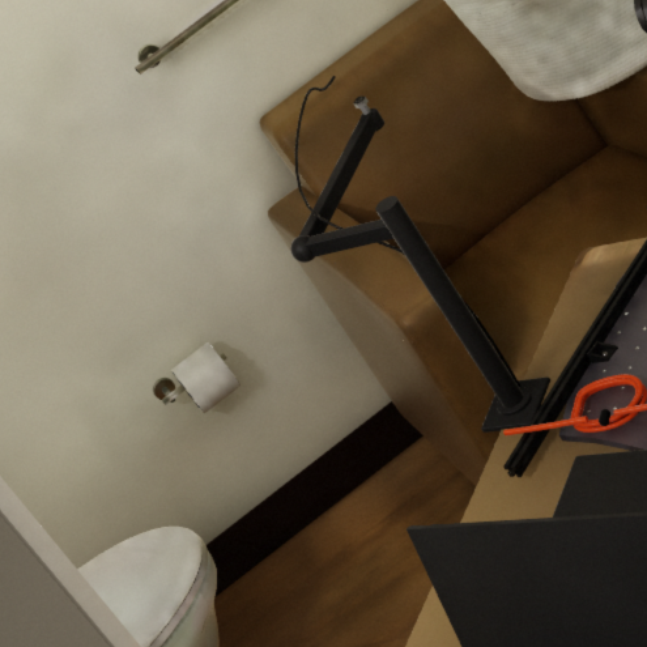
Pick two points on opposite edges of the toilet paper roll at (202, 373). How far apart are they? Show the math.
Real size ≈ 11.7 cm
Edge pixels: (189, 356), (222, 399)
Size in the image = √((222 - 189)² + (399 - 356)²) = 54 px
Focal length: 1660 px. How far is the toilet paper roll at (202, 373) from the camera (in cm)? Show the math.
Depth = focal length × real size / size in the image = 1660 × 11.7 / 54 = 359.7 cm
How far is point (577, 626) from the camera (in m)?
1.832
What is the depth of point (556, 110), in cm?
343.8
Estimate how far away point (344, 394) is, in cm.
374.2
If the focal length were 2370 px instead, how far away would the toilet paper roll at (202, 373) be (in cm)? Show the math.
Depth = focal length × real size / size in the image = 2370 × 11.7 / 54 = 513.5 cm
